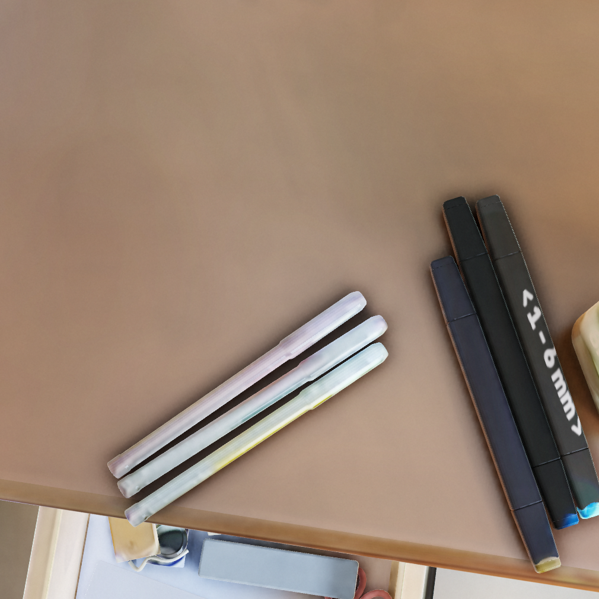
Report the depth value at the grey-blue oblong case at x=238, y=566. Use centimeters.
78.1 centimetres

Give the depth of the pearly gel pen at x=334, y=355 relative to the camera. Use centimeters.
55.1 centimetres

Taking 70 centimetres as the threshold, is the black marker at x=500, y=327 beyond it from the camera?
no

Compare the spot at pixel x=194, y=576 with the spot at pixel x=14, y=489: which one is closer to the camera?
the spot at pixel x=14, y=489

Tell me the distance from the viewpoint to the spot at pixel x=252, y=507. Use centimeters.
55.1 centimetres

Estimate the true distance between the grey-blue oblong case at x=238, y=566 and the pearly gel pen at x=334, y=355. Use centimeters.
28.2 centimetres

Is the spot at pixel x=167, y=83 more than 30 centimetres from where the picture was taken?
yes

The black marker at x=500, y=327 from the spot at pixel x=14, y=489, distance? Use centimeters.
24.4 centimetres

